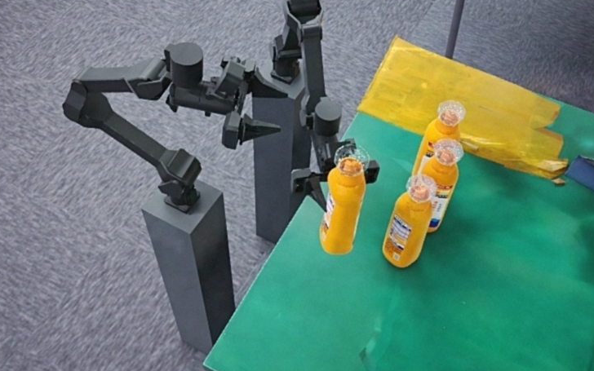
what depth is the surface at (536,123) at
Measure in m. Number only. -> 1.81
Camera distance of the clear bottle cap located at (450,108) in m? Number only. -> 1.42
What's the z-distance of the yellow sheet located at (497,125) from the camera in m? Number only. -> 1.79
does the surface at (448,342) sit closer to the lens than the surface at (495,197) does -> Yes
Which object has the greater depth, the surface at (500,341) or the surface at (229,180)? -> surface at (229,180)
